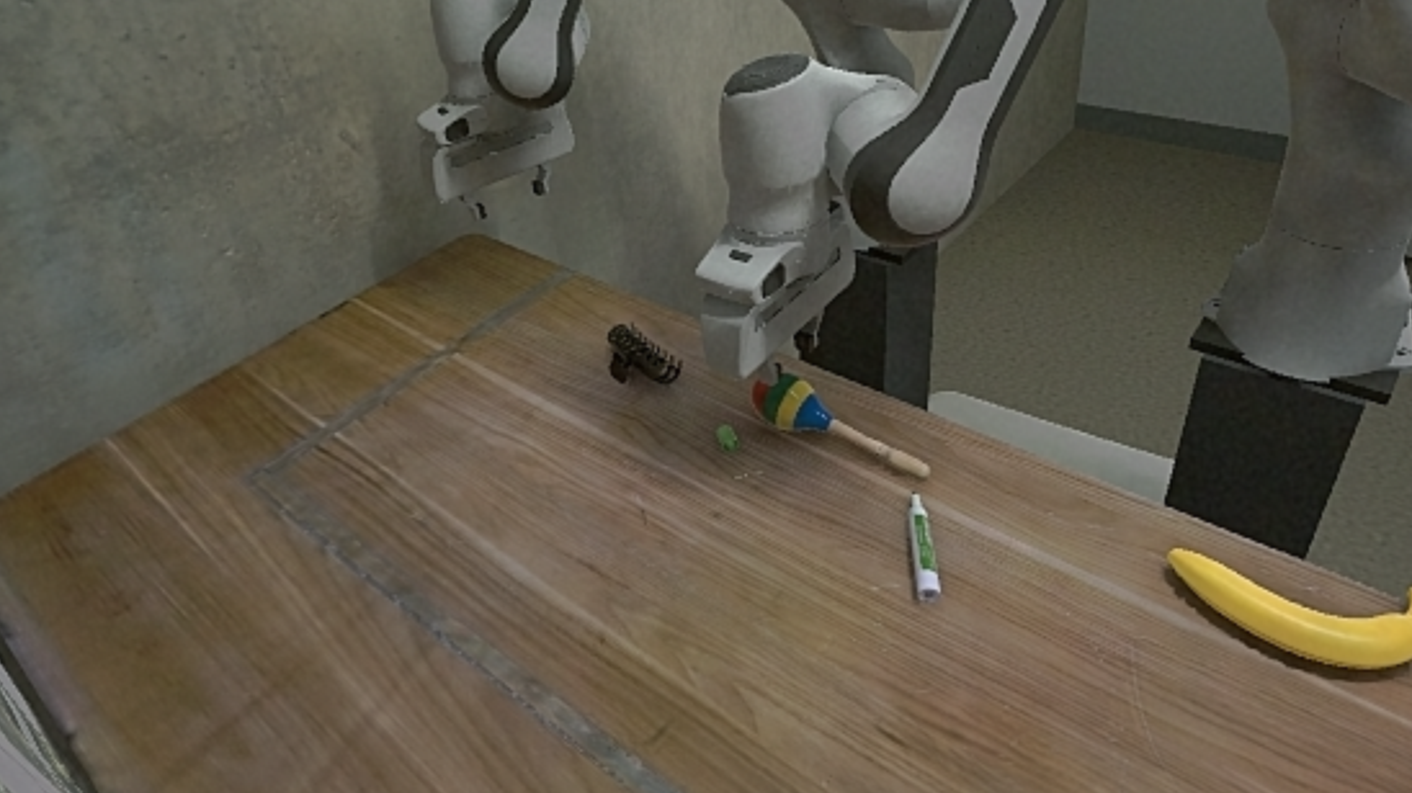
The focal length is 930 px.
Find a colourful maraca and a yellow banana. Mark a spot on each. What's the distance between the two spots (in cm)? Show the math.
Colourful maraca: at (784, 413), depth ≈ 92.6 cm
Yellow banana: at (1248, 606), depth ≈ 69.1 cm
Gap in the image plane ≈ 32.5 cm
Depth gap = 92.6 - 69.1 = 23.5 cm
Straight-line distance = √(gap in the image plane² + depth gap²) = √(32.5² + 23.5²) = 40.1 cm
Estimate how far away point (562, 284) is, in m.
1.255
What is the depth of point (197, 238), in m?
1.130
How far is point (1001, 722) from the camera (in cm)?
67.3
